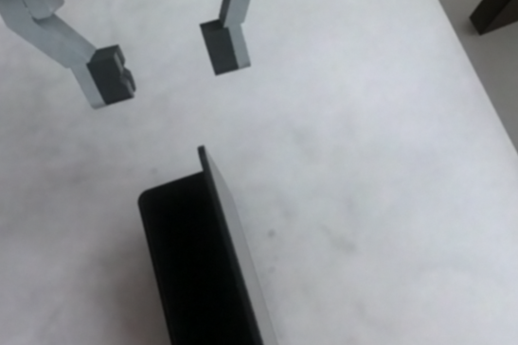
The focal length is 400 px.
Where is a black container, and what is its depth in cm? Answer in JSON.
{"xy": [238, 342], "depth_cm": 24.1}
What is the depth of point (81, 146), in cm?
27.6
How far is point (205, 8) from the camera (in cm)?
31.8
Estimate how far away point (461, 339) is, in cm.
25.3
